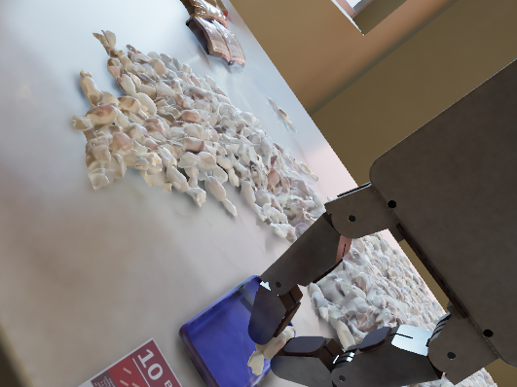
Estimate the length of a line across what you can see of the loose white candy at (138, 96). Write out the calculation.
Actual span ≈ 7.5 cm
Edges: (119, 77), (169, 127)
Apparent span = √((169 − 119)² + (127 − 77)²) = 71 px
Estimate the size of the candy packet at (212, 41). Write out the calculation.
Actual span ≈ 10.3 cm
Edges: (195, 16), (228, 63)
Apparent span = √((228 − 195)² + (63 − 16)²) = 57 px
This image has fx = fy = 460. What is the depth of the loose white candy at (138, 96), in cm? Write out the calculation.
Distance = focal length × actual span / apparent span = 460 × 7.5 / 71 = 48.6 cm
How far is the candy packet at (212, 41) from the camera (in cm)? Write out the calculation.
Distance = focal length × actual span / apparent span = 460 × 10.3 / 57 = 83.1 cm
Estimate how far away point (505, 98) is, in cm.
24.7
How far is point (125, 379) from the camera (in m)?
0.307
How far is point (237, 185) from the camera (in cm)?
61.3
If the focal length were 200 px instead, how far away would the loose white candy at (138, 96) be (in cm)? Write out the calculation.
Distance = focal length × actual span / apparent span = 200 × 7.5 / 71 = 21.1 cm
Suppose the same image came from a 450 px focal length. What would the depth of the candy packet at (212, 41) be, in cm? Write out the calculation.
Distance = focal length × actual span / apparent span = 450 × 10.3 / 57 = 81.3 cm
